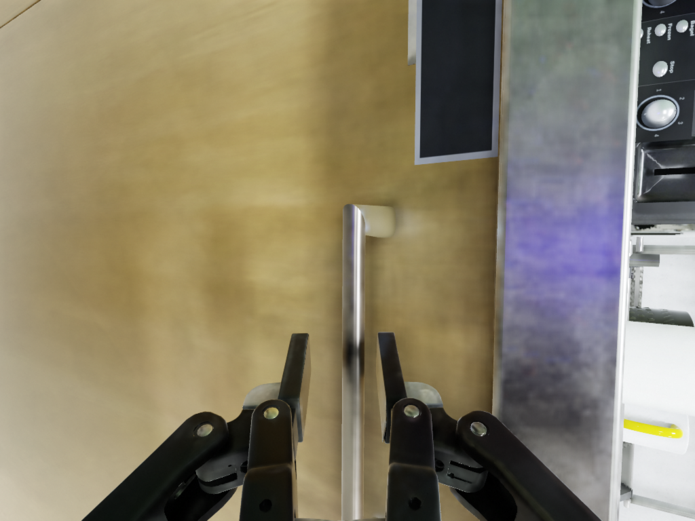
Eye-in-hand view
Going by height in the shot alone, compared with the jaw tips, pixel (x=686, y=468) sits lower.
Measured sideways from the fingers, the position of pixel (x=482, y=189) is 5.9 cm to the right.
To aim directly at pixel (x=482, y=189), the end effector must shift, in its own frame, up.
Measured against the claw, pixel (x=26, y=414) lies left.
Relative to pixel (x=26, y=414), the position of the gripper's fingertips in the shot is higher.
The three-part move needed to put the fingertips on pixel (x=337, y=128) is 0.3 cm to the left, 8.3 cm up and 7.5 cm forward.
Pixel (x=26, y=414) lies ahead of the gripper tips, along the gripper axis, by 16.3 cm.
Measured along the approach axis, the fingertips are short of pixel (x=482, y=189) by 2.8 cm.
